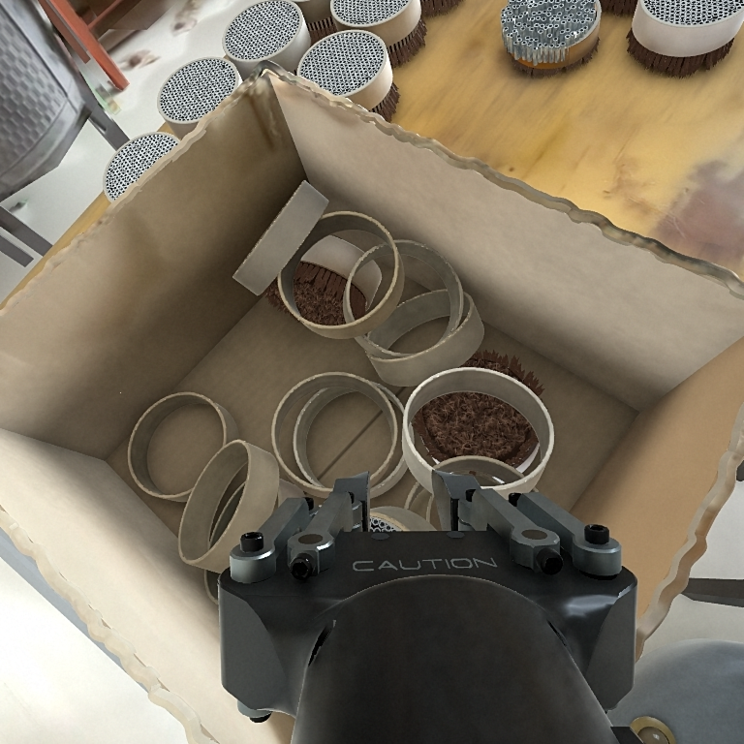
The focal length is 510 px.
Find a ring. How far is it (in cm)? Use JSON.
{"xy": [449, 348], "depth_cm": 35.7}
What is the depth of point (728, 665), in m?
0.751
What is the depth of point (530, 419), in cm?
33.7
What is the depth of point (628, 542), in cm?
24.6
